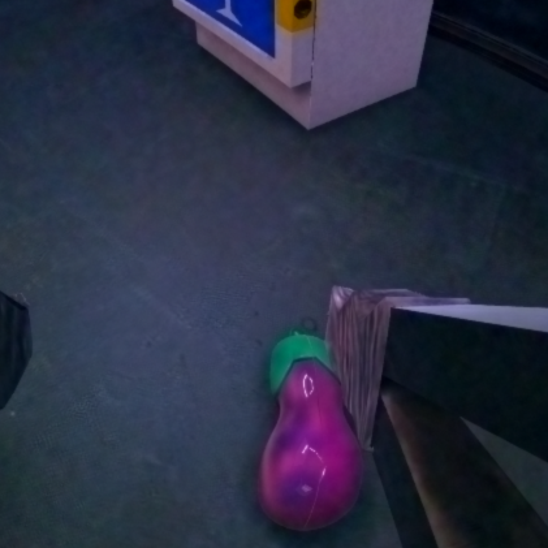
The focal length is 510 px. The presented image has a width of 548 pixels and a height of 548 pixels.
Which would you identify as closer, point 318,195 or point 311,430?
point 311,430

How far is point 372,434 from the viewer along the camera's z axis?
7.4 centimetres

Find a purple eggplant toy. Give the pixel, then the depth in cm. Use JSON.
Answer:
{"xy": [305, 471], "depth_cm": 16.0}

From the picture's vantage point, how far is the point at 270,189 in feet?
0.937

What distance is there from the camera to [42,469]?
0.613 feet

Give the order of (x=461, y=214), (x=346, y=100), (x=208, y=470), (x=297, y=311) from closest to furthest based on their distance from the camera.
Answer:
(x=208, y=470) < (x=297, y=311) < (x=461, y=214) < (x=346, y=100)

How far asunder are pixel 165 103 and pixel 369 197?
0.156 meters

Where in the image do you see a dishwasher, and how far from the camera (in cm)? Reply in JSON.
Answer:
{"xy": [365, 30], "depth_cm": 28.2}

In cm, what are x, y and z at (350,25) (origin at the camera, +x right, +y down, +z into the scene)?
(4.7, -14.4, 27.2)

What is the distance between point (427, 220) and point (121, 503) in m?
0.210

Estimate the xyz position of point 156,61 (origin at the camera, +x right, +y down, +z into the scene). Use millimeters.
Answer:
(-89, -166, 368)

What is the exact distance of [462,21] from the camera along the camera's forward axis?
0.405 meters

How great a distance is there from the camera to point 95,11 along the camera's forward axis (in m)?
0.432

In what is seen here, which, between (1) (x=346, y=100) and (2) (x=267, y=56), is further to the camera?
(1) (x=346, y=100)

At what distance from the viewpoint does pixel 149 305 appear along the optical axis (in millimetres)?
238

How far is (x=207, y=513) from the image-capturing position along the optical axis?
182mm

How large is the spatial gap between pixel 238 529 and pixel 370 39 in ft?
0.904

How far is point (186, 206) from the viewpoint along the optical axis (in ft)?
0.906
